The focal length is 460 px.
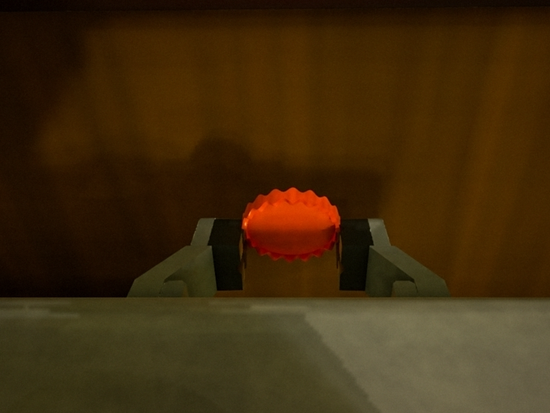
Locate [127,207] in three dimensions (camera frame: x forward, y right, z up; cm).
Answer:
(27.0, -8.6, 0.0)

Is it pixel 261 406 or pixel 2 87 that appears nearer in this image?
pixel 261 406

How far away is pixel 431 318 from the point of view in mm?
95

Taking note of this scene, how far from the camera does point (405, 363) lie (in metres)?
0.086

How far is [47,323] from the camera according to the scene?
9.8cm

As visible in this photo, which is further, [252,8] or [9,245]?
[9,245]

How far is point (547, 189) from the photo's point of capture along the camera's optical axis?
24.2cm

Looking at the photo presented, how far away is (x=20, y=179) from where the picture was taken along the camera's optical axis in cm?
26.4

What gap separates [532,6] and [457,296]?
0.726 feet

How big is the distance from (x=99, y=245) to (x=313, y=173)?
14.3 centimetres

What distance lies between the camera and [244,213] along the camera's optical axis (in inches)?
5.68

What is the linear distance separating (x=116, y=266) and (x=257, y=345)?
0.758 ft

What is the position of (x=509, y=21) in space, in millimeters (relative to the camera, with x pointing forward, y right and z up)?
(194, 103, 81)

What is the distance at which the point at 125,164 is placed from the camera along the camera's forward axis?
0.830 feet

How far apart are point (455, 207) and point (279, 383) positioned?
0.657ft

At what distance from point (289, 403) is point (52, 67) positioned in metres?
0.207

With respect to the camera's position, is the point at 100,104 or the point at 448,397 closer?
the point at 448,397

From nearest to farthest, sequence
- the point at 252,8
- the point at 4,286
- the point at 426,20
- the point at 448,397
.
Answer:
the point at 448,397
the point at 252,8
the point at 426,20
the point at 4,286

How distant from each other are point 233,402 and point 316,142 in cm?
17.2

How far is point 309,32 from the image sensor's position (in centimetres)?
20.4

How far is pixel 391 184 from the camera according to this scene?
247mm

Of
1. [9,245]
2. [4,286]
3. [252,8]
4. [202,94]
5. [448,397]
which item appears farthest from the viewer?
[4,286]

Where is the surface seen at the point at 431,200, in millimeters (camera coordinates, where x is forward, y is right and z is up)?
(252, 88, 3)
